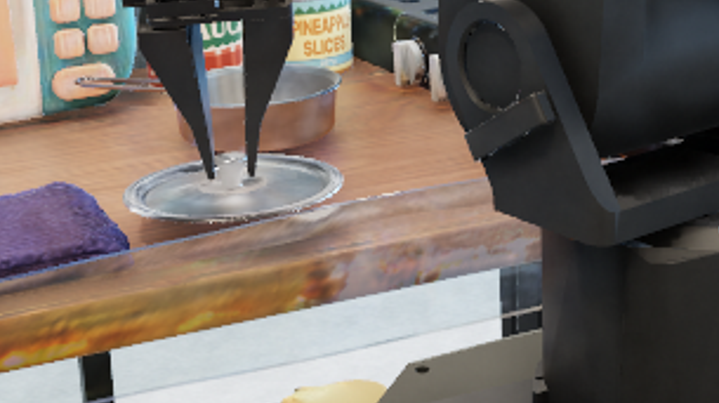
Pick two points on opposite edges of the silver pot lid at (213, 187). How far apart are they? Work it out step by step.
Real size ~ 9.9 cm
Edge pixels: (122, 195), (344, 177)
Apparent size = sqrt((344 - 122)**2 + (195 - 177)**2) = 223 px
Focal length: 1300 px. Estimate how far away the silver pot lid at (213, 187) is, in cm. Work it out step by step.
Distance from the camera = focal length * real size / apparent size = 1300 * 9.9 / 223 = 57.7 cm
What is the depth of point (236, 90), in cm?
78.4
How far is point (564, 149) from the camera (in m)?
0.32
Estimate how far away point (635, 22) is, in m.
0.32
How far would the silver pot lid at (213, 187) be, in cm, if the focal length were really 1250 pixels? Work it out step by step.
Distance from the camera = focal length * real size / apparent size = 1250 * 9.9 / 223 = 55.5 cm
